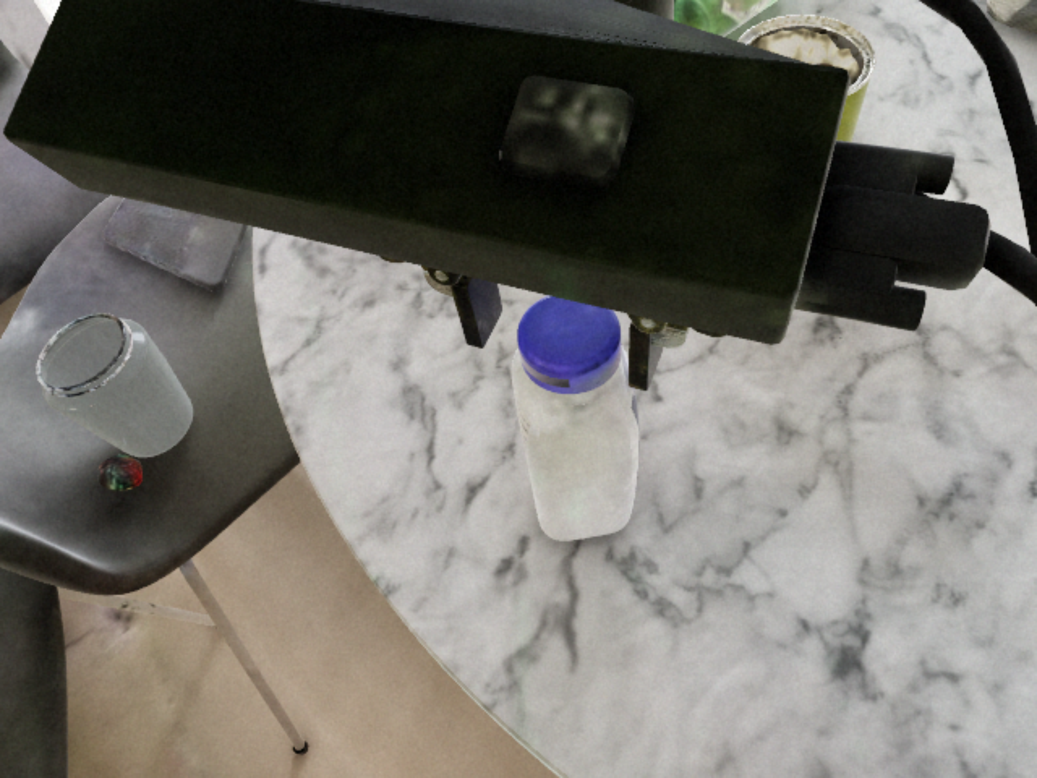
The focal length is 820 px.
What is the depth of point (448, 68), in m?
0.126
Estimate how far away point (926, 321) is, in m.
0.460
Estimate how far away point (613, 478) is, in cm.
34.8
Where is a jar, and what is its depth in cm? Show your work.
Pixel: (127, 396)
Endpoints: (90, 430), (148, 334)
Span in pixels = sqrt((148 - 90)^2 + (430 - 334)^2) = 112 px
Physical span ≈ 10.3 cm
Distance from the camera = focal length * physical span / span in pixels = 820 * 10.3 / 112 = 75.4 cm
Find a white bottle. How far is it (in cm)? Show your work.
Pixel: (582, 501)
Endpoints: (523, 448), (639, 428)
Span in pixels = sqrt((639 - 523)^2 + (448 - 428)^2) = 118 px
Physical span ≈ 4.9 cm
Distance from the camera = focal length * physical span / span in pixels = 820 * 4.9 / 118 = 34.1 cm
